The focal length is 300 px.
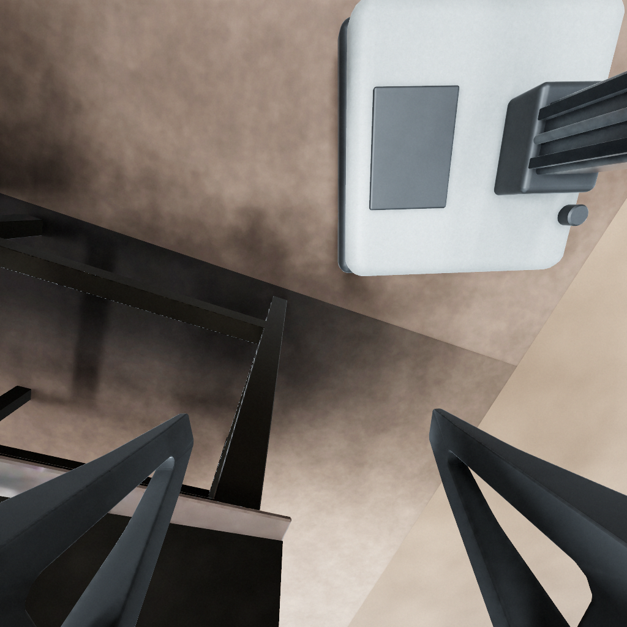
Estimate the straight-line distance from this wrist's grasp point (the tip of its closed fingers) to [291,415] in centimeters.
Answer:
89.9

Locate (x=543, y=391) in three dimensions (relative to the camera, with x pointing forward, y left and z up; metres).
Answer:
(0.974, -0.752, -0.255)

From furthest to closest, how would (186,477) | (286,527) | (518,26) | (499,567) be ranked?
1. (186,477)
2. (518,26)
3. (286,527)
4. (499,567)

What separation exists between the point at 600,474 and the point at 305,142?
154.3 cm

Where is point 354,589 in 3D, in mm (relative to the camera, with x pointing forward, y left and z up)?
(1276, -175, -1185)

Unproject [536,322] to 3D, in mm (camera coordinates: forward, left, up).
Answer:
(889, -667, -28)

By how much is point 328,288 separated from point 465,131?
1.479 feet

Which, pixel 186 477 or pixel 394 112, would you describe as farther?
pixel 186 477

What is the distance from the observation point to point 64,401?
906mm

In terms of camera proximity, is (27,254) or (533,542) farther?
(533,542)

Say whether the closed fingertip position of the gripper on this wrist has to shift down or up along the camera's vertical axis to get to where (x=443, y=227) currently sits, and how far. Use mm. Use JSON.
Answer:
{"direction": "up", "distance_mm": 214}

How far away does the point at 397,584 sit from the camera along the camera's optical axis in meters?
1.277

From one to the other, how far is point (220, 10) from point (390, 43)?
0.386 meters

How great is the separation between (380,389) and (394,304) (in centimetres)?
28.3

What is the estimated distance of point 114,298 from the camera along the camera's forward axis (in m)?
0.568

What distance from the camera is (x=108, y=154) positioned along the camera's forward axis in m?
0.692

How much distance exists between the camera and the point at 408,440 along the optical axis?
40.02 inches

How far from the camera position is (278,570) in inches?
7.40

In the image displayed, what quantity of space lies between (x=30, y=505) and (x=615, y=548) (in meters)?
0.099

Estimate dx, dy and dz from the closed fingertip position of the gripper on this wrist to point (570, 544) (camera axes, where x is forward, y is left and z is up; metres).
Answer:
(-0.058, -0.047, 0.000)

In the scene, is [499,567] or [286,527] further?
[286,527]

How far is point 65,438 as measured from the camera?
3.118ft

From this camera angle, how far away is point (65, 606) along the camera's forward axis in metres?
0.147

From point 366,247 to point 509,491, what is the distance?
1.855ft

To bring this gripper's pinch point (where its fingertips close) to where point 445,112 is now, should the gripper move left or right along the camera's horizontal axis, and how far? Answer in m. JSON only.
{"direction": "right", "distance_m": 0.233}

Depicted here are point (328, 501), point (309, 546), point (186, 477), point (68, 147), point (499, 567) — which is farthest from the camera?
point (309, 546)

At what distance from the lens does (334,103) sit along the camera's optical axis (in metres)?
0.679
